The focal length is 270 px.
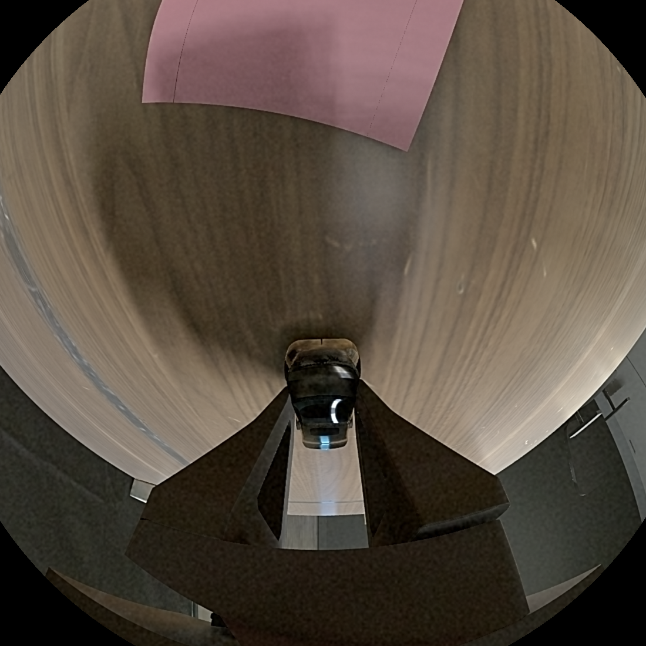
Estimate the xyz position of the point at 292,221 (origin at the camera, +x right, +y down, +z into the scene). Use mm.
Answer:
(-9, -30, 73)

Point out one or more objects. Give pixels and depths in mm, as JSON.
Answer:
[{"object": "pink sticky note", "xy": [253, 16], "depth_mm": 31}, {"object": "black toy car", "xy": [332, 364], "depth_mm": 93}]

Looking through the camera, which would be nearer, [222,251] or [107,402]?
[222,251]

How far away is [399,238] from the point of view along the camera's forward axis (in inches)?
3.02

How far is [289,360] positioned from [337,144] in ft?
0.24

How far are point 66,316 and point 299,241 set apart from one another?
0.14 metres

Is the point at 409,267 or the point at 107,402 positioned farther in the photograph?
the point at 107,402

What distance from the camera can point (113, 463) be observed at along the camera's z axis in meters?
0.35

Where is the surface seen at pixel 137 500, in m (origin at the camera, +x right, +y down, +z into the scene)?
(-0.424, 0.419, 0.414)

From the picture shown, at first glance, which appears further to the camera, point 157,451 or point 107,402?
point 157,451

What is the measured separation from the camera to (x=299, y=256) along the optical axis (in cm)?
8.1

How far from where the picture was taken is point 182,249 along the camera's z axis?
7.8 centimetres

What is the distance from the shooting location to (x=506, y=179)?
0.06 meters

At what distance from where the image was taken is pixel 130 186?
0.06 m

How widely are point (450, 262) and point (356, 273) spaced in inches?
1.31

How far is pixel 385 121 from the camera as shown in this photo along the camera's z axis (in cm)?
5.1

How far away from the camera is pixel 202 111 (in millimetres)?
49

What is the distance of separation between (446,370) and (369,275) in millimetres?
72
